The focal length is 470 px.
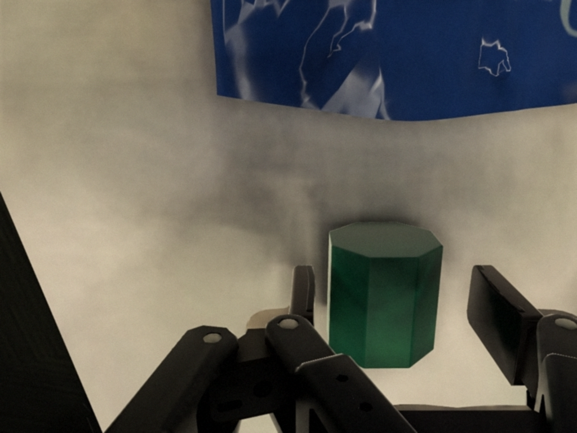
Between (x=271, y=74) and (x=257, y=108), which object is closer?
(x=271, y=74)

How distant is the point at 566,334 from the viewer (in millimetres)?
112

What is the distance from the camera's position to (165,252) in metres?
0.186

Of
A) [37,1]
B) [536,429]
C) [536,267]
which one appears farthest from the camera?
[536,267]

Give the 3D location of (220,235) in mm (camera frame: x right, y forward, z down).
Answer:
(-27, 184, 8)

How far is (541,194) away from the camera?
17.7 cm

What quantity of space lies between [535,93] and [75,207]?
0.537 feet

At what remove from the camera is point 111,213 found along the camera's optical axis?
18.2 centimetres

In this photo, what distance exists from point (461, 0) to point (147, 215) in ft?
0.422

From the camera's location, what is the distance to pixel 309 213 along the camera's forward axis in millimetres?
181

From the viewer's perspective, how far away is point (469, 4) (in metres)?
0.130

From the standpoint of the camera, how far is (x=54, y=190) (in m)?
0.179

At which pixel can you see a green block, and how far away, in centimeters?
(377,276), 14.7 centimeters

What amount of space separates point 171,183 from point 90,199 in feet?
0.106

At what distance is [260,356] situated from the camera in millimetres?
114

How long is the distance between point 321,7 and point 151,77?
2.87 inches

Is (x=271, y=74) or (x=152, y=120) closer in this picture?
(x=271, y=74)

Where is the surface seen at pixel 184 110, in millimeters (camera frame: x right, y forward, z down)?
(-38, 170, -38)
